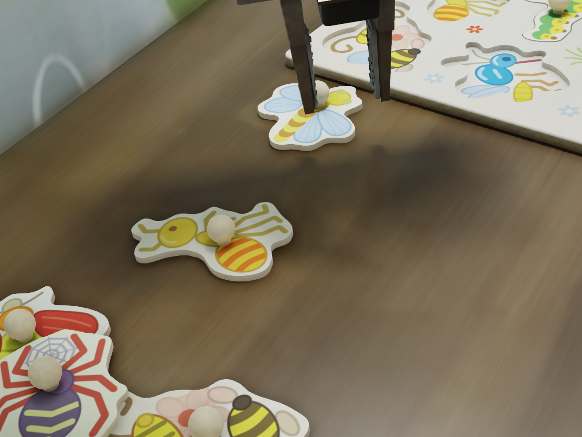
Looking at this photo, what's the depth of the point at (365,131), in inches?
18.0 inches

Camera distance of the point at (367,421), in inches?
12.6 inches

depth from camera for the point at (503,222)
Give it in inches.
15.5 inches

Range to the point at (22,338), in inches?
14.2 inches

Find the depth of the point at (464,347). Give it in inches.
13.4 inches

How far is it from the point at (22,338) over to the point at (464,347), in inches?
7.0 inches

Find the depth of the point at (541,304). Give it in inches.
13.9 inches

